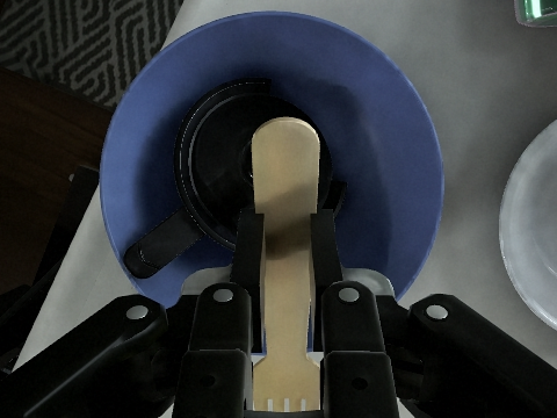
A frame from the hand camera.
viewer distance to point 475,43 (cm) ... 34
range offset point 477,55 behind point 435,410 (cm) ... 21
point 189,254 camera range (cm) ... 35
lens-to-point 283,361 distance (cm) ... 23
